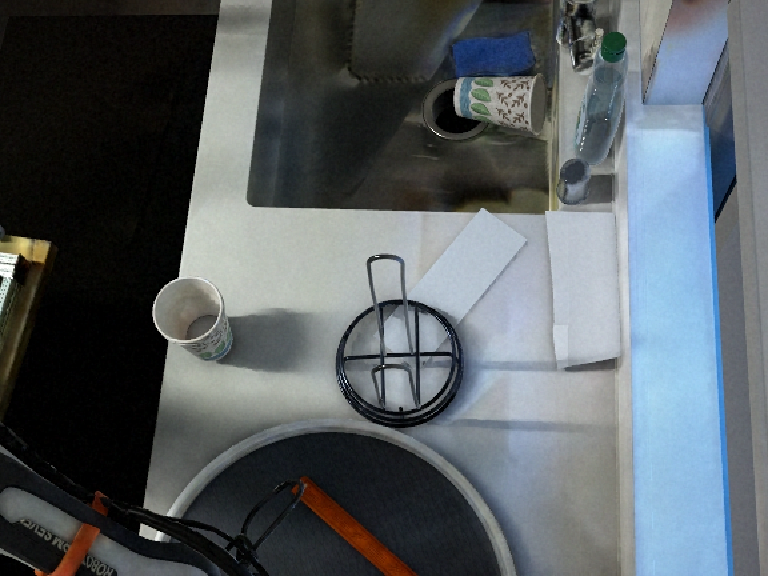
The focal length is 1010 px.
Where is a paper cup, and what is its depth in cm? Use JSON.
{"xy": [511, 108], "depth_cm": 156.3}
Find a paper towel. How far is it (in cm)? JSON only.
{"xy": [471, 271], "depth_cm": 133.7}
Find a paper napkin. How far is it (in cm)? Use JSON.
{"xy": [590, 254], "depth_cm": 131.2}
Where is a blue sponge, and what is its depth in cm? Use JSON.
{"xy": [498, 55], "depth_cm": 166.3}
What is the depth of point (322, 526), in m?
1.222
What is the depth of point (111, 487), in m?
2.191
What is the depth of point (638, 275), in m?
1.199
